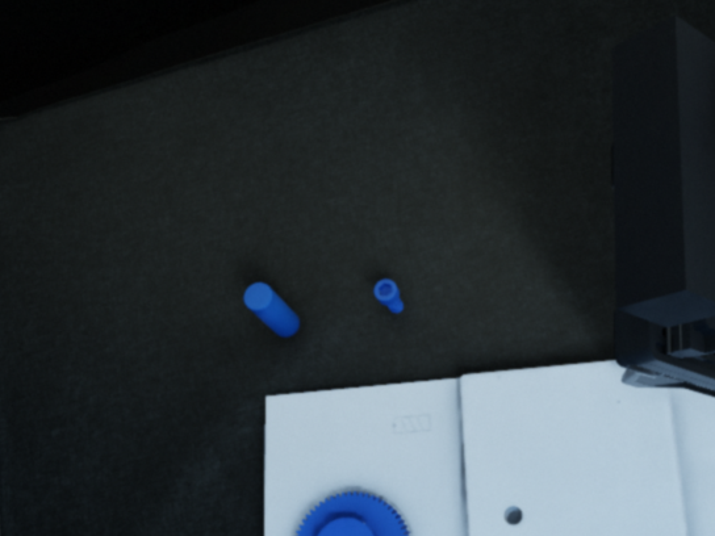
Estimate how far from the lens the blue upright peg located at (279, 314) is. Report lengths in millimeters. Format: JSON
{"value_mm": 555}
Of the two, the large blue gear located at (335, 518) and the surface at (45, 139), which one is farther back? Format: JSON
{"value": "surface at (45, 139)"}
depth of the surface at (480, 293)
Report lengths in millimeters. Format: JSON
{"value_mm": 563}
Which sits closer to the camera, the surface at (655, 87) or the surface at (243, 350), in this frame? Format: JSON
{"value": "surface at (655, 87)"}
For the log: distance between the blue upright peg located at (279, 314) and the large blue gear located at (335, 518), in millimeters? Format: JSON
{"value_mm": 114}
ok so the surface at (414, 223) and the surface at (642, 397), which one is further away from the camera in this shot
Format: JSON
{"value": "surface at (414, 223)"}
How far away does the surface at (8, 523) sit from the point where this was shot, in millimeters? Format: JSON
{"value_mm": 582}
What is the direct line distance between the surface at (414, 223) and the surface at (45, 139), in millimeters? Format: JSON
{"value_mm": 254}
